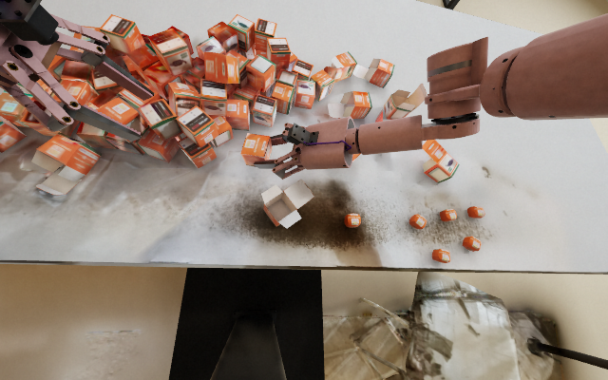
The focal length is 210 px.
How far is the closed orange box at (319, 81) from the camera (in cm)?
58.6
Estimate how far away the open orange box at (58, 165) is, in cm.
38.6
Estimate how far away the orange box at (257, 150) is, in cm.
45.6
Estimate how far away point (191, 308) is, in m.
0.82
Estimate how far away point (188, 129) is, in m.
0.39
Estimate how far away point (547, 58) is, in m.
0.15
